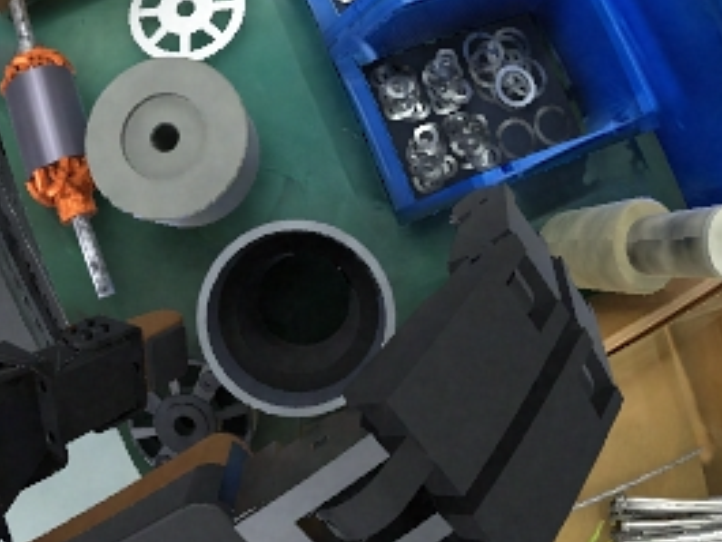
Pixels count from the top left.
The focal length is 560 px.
As the crow flies, the thick grey cylinder at (181, 107) to the grey motor housing at (238, 271) is 0.099 metres.
Between the grey motor housing at (238, 271) and the spot at pixel (410, 17), the greater distance from the camera belongs to the spot at pixel (410, 17).
The spot at pixel (306, 467) and the spot at pixel (445, 162) are 0.255 metres apart.
The nearer to the camera, of the thick grey cylinder at (181, 107) and the spot at pixel (445, 162), is the thick grey cylinder at (181, 107).
The spot at pixel (461, 39) lies at roughly 0.320 metres from the camera.
